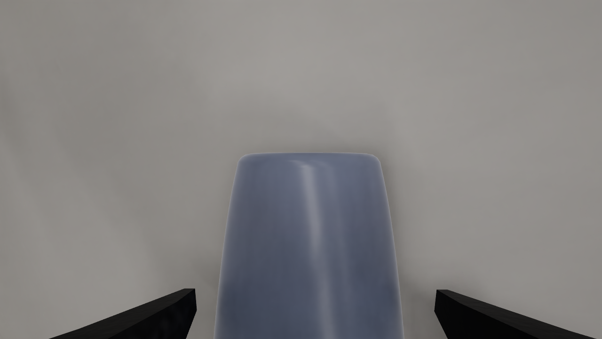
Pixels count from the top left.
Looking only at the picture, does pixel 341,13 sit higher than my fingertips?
Yes.

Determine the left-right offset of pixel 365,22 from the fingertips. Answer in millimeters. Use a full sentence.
To line the gripper up with pixel 365,22, it needs to move 23 millimeters right.

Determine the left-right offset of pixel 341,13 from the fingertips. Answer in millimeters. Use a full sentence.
To line the gripper up with pixel 341,13, it needs to move 13 millimeters right.

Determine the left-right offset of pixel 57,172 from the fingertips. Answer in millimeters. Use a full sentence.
To line the gripper up with pixel 57,172, it needs to move 181 millimeters left.

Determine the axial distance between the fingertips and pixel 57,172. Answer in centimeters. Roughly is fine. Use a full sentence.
In the gripper's forward direction, the gap from the tips to pixel 57,172 measures 11 centimeters.

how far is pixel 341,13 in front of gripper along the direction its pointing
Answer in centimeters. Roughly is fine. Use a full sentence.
Pixel 341,13 lies ahead of the gripper tips, along the gripper axis, by 5 centimeters.

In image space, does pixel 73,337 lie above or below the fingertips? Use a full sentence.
Pixel 73,337 appears below the fingertips in the photo.

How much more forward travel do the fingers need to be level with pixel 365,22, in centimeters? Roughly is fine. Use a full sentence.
Depth-wise, along the approach, pixel 365,22 lies in front of the fingers by 5 centimeters.

